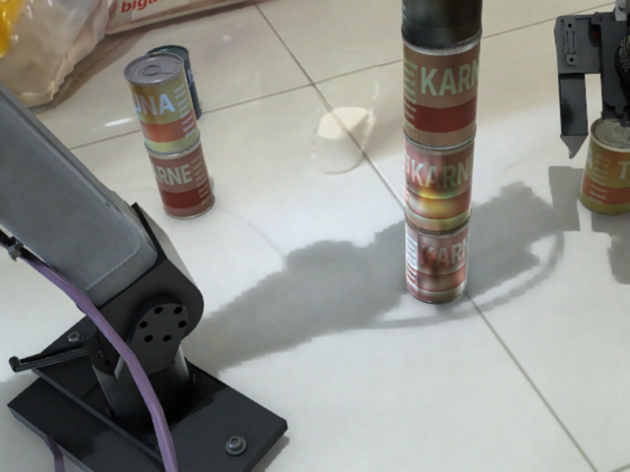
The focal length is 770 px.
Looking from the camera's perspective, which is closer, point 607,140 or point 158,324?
point 158,324

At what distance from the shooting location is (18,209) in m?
0.422

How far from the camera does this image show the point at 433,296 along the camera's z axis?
654 mm

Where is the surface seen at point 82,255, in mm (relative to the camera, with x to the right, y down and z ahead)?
(-137, 11, 455)

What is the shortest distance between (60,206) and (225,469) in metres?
0.218

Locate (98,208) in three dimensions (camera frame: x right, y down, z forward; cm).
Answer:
(-12.5, -1.6, 44.6)

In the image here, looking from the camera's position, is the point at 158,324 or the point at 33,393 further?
the point at 33,393

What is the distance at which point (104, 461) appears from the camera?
555 millimetres

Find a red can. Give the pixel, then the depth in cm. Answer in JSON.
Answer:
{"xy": [438, 254], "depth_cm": 62.0}

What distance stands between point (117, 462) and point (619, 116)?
18.15 inches

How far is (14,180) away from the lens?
41.0 cm

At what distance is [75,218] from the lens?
441 millimetres

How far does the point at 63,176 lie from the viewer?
42.4 cm

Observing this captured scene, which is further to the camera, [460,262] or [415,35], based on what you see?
[460,262]

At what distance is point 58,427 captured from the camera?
1.905 ft

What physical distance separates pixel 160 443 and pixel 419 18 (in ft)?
0.988

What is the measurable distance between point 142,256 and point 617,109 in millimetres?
380

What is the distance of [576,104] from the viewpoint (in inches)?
24.67
